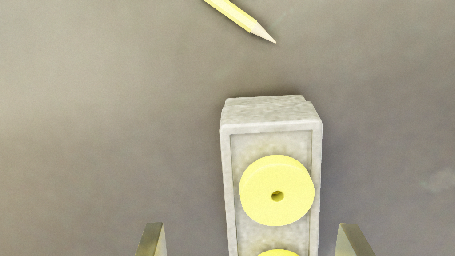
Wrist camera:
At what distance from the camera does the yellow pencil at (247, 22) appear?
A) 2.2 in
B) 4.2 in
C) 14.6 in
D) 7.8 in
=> D)
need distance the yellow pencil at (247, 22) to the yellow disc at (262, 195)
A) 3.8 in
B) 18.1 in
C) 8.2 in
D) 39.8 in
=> A)
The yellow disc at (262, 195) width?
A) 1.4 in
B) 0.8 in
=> A)
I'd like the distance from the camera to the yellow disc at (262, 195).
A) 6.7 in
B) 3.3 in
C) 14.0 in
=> A)
